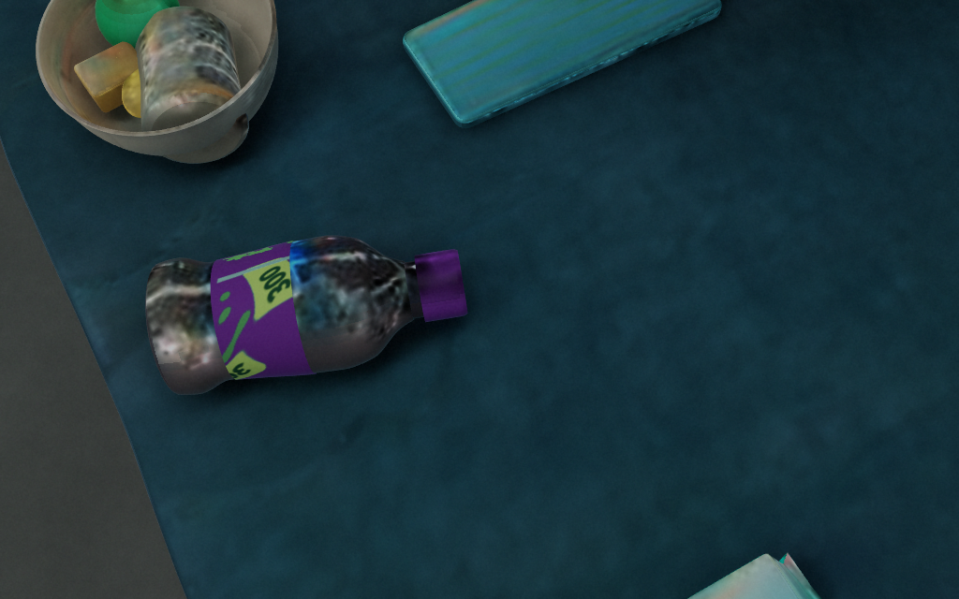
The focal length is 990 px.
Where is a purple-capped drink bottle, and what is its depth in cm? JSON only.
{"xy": [228, 306], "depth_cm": 41.6}
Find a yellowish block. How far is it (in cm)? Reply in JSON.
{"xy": [95, 70], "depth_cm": 48.3}
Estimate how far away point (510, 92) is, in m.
0.506
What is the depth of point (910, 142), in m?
0.496
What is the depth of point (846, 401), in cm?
44.9
